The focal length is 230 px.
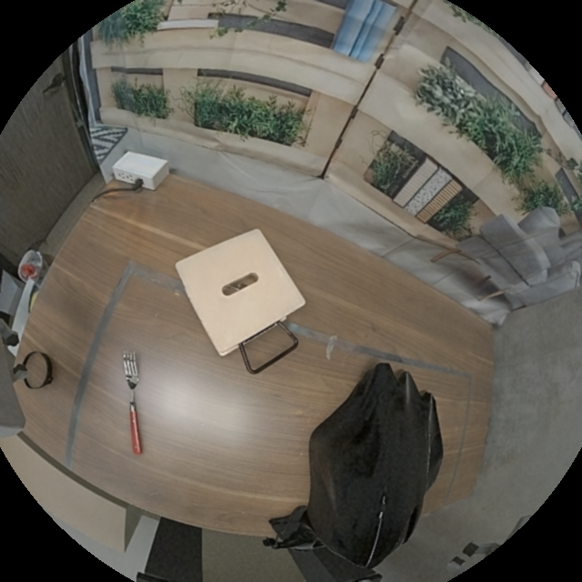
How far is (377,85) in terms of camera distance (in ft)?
0.780

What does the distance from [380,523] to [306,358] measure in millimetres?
338

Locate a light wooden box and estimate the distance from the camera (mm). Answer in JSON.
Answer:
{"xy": [198, 277], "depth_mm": 309}

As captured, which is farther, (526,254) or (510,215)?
(526,254)

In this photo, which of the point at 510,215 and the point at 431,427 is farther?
the point at 431,427

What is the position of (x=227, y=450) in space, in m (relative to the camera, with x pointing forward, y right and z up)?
(0.329, -0.114, -0.287)

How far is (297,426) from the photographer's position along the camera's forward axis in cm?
38.3

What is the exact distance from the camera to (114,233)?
15.15 inches

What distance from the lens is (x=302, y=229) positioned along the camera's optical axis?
53.7 centimetres

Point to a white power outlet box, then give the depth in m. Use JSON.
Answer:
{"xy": [129, 165], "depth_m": 0.396}

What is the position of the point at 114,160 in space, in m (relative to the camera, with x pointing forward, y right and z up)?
(0.488, -0.568, 0.419)

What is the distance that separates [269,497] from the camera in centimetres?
31.2

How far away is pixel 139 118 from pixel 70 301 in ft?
1.455

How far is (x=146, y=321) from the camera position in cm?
36.0

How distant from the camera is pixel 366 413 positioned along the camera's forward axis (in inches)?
13.65

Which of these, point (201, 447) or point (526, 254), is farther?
point (526, 254)

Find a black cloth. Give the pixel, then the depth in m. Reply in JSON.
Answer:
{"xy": [381, 477], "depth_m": 0.249}

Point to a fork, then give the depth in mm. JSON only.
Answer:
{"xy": [135, 440], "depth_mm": 270}

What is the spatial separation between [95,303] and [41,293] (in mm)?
174

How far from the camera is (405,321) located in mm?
548

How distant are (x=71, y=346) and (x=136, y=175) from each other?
403 millimetres
